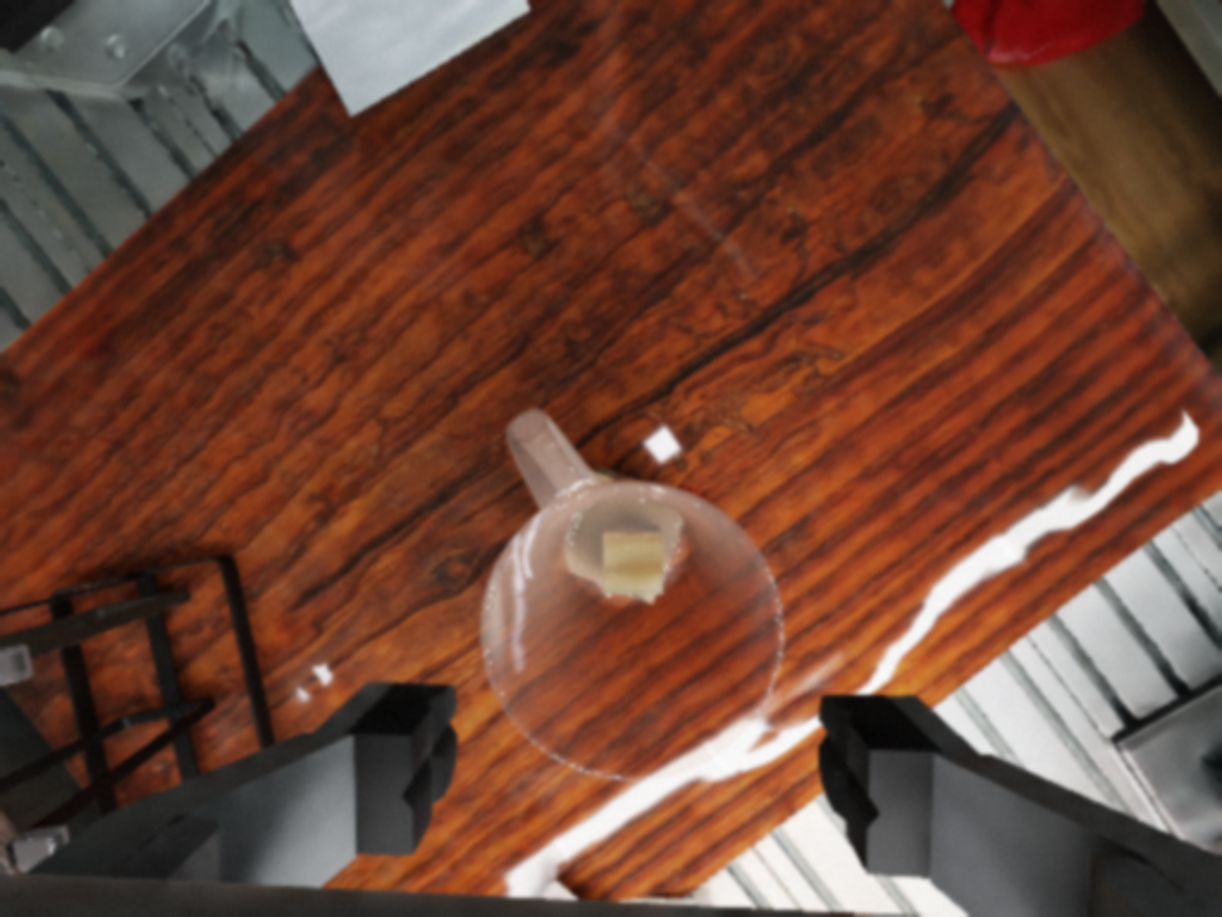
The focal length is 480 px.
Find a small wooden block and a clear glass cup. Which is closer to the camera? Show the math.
Small wooden block: at (624, 559), depth ≈ 23.7 cm
Clear glass cup: at (547, 598), depth ≈ 20.2 cm
Compare the depths: 20.2 < 23.7
Closer: clear glass cup
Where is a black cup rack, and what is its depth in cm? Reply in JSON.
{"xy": [63, 622], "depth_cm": 31.0}
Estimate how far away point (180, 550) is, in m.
0.339
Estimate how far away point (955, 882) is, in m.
0.062
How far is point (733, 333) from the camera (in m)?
0.324
